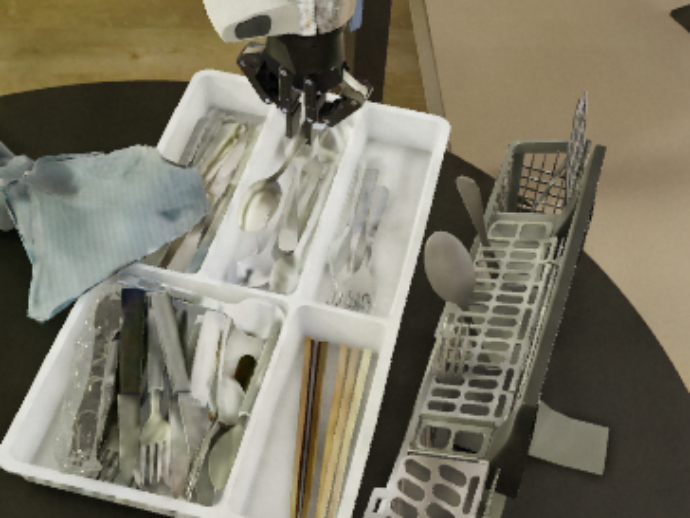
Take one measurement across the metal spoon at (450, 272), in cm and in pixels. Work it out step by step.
Physical size ≈ 5.6 cm
Opposite edges: (450, 233), (450, 301)
Size in pixels = 301 - 233 = 68 px
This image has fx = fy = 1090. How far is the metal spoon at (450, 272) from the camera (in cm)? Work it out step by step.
Depth = focal length × physical size / size in pixels = 1090 × 5.6 / 68 = 89.8 cm
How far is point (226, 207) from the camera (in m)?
1.124
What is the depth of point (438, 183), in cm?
118.5
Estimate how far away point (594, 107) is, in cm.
236.7
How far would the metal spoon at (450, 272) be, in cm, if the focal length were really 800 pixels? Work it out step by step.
Depth = focal length × physical size / size in pixels = 800 × 5.6 / 68 = 65.9 cm
